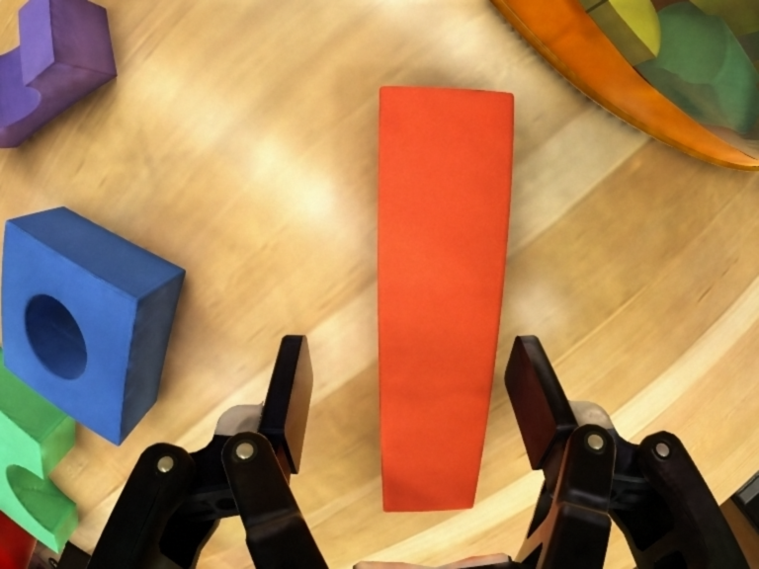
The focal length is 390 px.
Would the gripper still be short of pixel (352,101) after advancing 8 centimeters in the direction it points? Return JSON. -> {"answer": false}
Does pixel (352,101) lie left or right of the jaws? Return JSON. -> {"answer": "left"}
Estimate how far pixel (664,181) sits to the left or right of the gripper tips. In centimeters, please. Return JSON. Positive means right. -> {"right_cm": 11.1}
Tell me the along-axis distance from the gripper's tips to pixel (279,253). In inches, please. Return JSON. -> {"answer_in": 1.3}
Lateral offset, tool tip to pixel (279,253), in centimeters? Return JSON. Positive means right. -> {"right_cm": -4.8}
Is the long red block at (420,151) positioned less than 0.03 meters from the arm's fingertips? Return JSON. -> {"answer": false}
